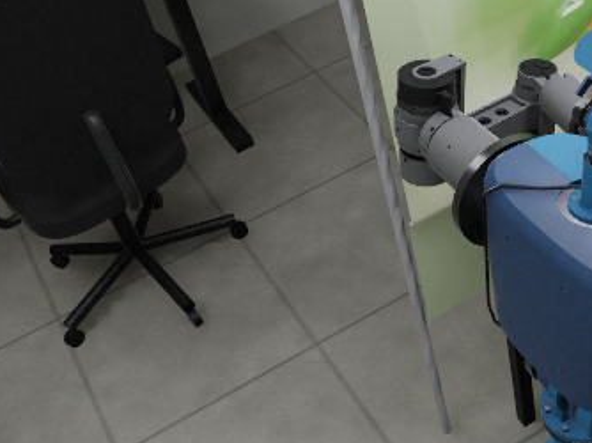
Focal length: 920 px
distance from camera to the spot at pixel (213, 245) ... 2.98 m
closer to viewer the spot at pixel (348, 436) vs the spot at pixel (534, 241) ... The spot at pixel (534, 241)
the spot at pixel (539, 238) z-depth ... 1.00 m
